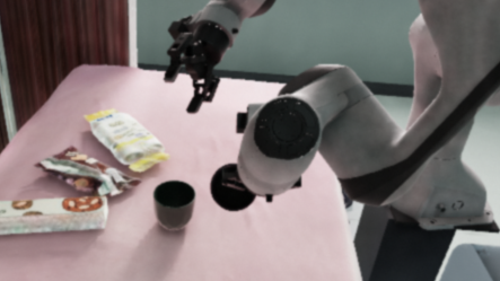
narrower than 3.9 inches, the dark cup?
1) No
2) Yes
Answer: 2
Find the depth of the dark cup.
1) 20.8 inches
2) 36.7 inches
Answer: 2
